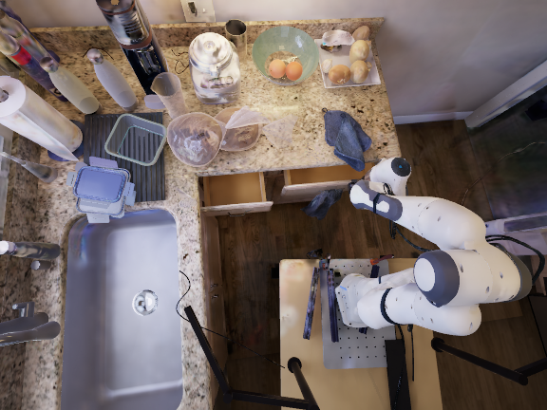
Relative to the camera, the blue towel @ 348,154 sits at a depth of 116 cm.
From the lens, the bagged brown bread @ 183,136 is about 103 cm away.
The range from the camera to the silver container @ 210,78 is 108 cm.
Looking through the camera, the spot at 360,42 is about 119 cm away.
